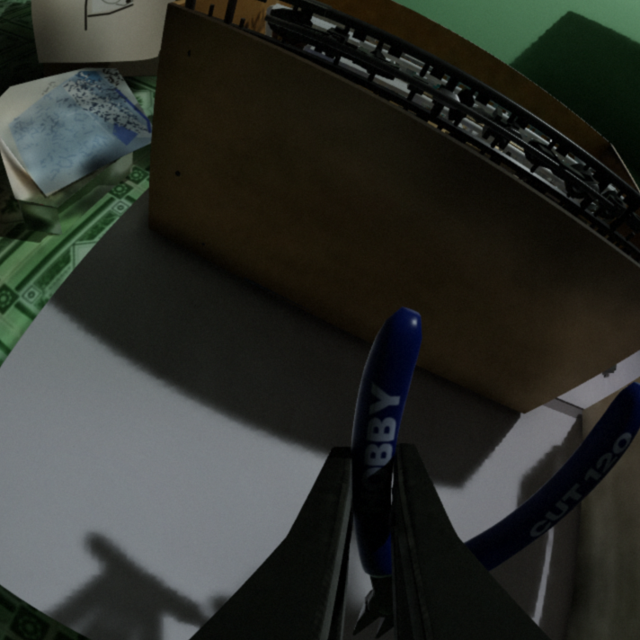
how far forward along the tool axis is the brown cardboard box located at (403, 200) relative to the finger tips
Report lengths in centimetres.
around 10.7 centimetres

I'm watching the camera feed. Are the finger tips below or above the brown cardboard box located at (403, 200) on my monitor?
below

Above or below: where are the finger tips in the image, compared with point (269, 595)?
above

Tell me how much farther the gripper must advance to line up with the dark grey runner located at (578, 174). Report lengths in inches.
around 3.3 inches

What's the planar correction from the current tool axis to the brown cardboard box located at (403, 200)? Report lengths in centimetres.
1.3 centimetres to the right, then 3.2 centimetres up

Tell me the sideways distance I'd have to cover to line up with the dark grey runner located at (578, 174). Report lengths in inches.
3.2 inches to the right

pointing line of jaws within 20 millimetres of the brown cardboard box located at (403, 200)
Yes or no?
no

